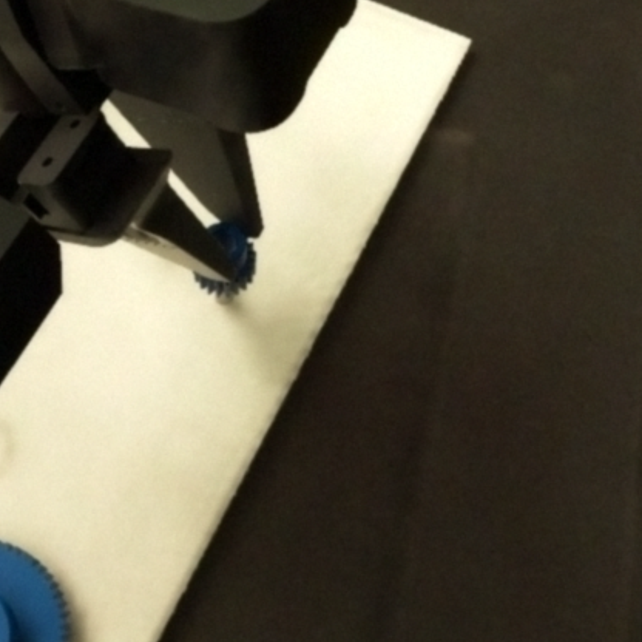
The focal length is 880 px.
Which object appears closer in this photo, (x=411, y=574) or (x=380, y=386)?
(x=411, y=574)

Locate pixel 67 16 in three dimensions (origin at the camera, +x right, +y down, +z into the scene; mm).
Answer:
(-50, -60, 168)

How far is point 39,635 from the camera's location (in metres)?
0.27

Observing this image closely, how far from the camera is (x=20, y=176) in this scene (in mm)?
201

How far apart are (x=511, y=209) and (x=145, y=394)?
160mm

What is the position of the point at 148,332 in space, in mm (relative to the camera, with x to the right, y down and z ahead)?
(-63, 4, 316)

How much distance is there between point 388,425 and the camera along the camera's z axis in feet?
1.04

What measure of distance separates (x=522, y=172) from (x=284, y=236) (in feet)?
0.33

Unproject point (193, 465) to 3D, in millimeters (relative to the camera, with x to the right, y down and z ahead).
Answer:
(-44, 49, 299)

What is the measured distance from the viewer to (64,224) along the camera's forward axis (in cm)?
21.2

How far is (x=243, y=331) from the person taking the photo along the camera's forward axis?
31.9 cm

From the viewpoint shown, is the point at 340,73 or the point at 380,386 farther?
the point at 340,73

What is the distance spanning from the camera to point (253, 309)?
12.72 inches

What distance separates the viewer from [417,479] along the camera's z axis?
311mm

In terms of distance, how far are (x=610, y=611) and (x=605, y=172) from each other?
16.8 cm

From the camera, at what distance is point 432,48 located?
37.5 centimetres

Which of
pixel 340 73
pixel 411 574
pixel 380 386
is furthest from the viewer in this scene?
pixel 340 73

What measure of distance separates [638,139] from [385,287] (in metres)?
0.13

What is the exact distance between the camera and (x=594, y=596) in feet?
0.99

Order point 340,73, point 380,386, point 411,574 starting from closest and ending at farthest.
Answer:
1. point 411,574
2. point 380,386
3. point 340,73

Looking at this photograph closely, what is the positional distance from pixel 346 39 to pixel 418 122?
0.167 ft

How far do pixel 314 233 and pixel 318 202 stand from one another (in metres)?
0.01
